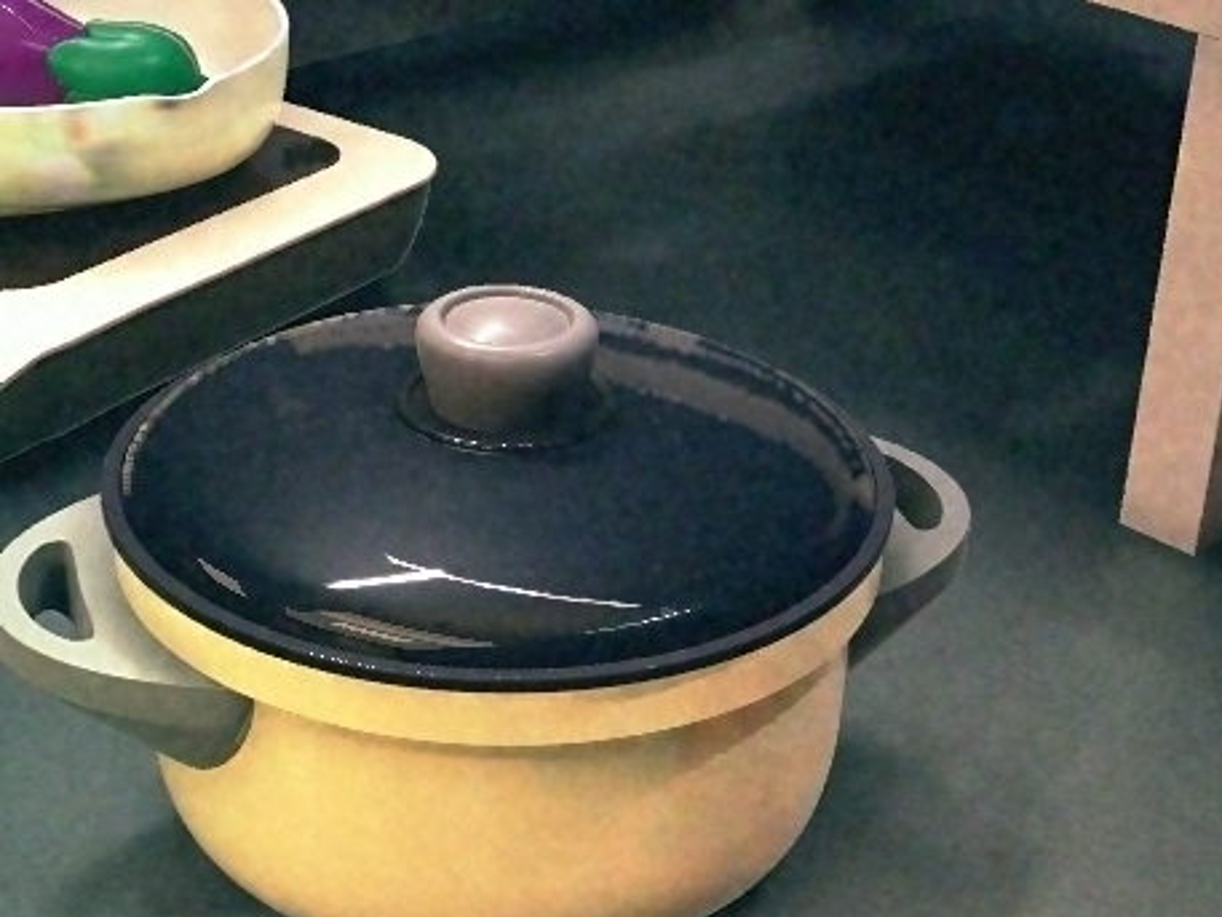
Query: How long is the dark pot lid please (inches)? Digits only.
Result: 4.6
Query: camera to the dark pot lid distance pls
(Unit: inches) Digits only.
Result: 13.9
